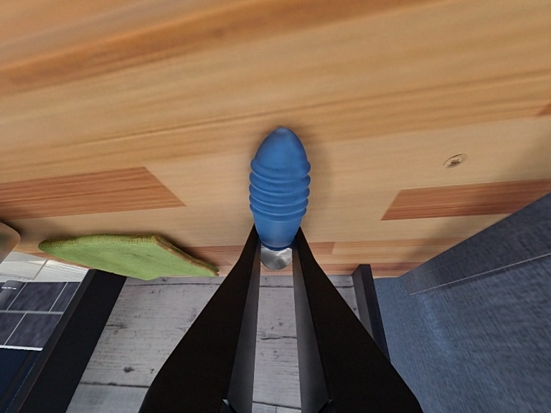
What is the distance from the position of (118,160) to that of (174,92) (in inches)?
1.71

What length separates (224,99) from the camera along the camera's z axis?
0.168 feet

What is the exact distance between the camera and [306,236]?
0.130 meters

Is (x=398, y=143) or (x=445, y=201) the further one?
(x=445, y=201)

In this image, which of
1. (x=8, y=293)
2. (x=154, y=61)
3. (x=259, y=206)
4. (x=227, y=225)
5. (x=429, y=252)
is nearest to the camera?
(x=154, y=61)

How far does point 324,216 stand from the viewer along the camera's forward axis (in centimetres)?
10.5

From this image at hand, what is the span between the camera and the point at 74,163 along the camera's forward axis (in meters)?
0.074

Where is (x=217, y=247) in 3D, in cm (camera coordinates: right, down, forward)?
(-5.1, 3.6, 15.4)

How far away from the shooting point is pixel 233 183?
0.270ft

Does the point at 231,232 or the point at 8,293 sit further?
the point at 8,293

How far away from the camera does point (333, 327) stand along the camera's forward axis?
56mm

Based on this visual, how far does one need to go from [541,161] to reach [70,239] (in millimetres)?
267

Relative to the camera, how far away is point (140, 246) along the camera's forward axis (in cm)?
13.1

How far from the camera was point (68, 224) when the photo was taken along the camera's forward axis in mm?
124

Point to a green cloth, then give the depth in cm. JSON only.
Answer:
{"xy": [107, 252], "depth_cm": 14.6}

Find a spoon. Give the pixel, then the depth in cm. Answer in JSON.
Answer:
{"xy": [281, 211], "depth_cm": 6.8}

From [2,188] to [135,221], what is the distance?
0.186 feet

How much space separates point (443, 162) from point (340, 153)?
0.041 metres

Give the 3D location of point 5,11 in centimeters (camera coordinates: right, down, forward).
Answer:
(-5.7, -4.1, 3.8)
